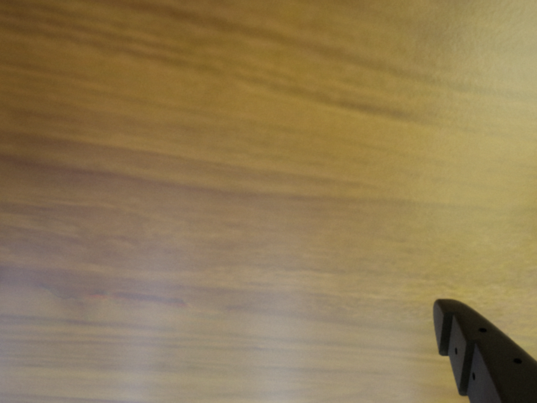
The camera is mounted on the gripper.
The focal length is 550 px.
how far left-right is the surface at (x=515, y=120) relative to the hand
(in inches) Just the number. Positive means right.
Answer:
2.1
what correction lines the end effector up with the surface at (x=114, y=39)? horizontal and vertical
(in inches) Just the number. Count right and down as positive.
Answer:
[-2.8, -1.9]
From this vantage point, how far off is the surface at (x=515, y=120)? (in inches) Just the number.
Answer:
7.2
vertical offset, wrist-cam image, gripper line to the surface at (x=515, y=120)
(in inches) Just the number. Use signs: + is down.
Answer:
-0.8
What is the Euclidean distance from the gripper fingertips to the surface at (x=253, y=222)? (in inches) Just the number.
Answer:
3.6
